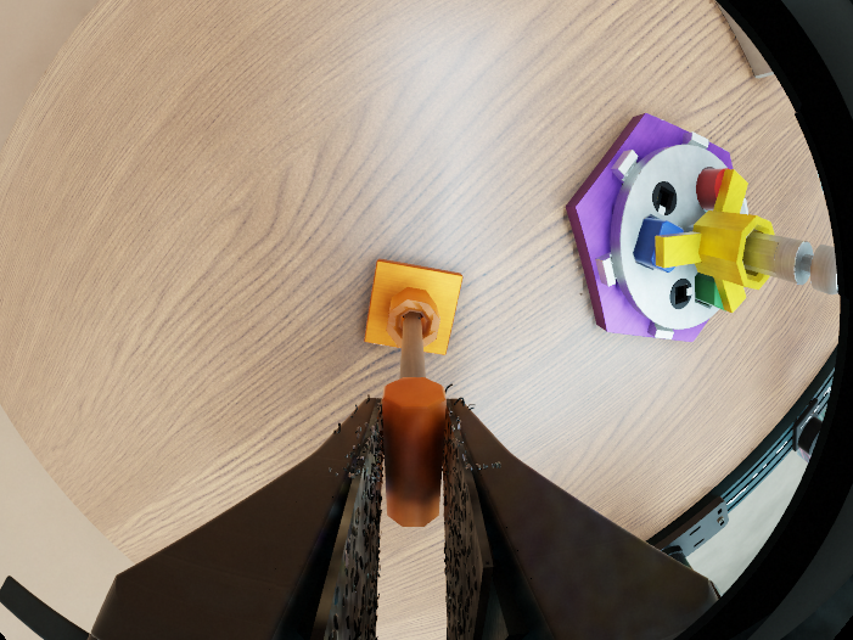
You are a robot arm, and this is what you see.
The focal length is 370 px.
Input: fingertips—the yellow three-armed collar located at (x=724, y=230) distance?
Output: 17.2 cm
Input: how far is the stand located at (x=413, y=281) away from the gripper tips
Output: 12.1 cm
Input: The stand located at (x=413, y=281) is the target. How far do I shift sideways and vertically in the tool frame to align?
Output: left 0.1 cm, down 1.0 cm
